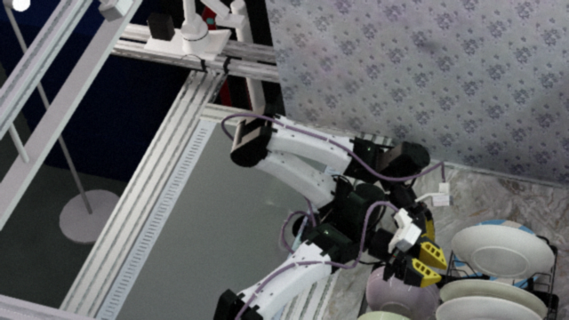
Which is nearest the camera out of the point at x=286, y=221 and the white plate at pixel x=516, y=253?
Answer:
the white plate at pixel x=516, y=253
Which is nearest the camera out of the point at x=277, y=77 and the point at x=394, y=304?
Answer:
the point at x=394, y=304
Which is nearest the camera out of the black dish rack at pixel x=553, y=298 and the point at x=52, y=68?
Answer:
the black dish rack at pixel x=553, y=298
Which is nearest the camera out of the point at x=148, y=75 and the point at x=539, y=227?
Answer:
the point at x=539, y=227
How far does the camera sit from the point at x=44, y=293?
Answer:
~3.70 m
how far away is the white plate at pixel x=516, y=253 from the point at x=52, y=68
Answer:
~1.86 m
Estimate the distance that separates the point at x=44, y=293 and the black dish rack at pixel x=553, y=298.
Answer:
~1.81 m
